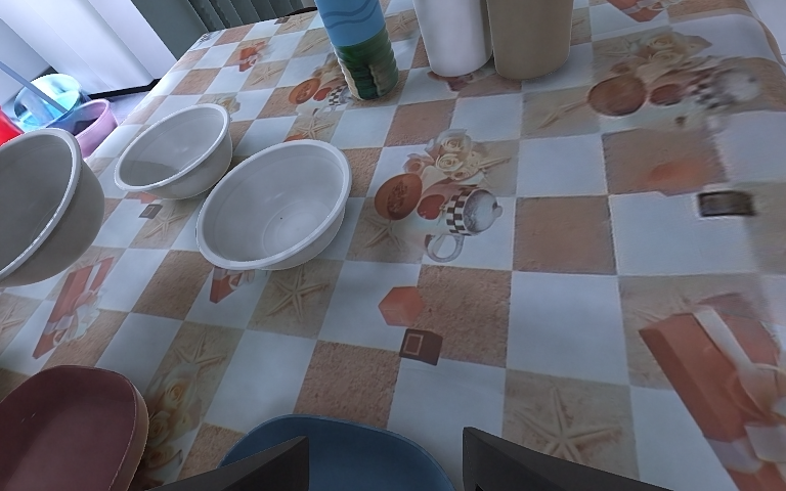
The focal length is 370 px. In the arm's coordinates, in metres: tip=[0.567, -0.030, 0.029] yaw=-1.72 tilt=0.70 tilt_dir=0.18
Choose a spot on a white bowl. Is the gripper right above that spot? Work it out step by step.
White bowl: at (288, 220)
Spot straight below the gripper: (443, 478)
Error right in the image ~ -0.131 m
Error up in the image ~ 0.205 m
Image right, in the arm's axes = (cos(yaw), sin(yaw)) = (cos(-1.72), sin(-1.72)) = (-0.149, -0.989)
Image up, in the arm's axes = (-sin(yaw), cos(yaw)) = (0.989, -0.149)
Move = error right * image right + error up * image up = -0.131 * (-0.149, -0.989) + 0.205 * (0.989, -0.149) = (0.222, 0.099) m
New position = tip + move = (0.567, -0.030) + (0.222, 0.099) = (0.789, 0.069) m
Length of the move = sqrt(0.222**2 + 0.099**2) = 0.243 m
Lined up (within 0.02 m)? 0.243 >= 0.02, so no
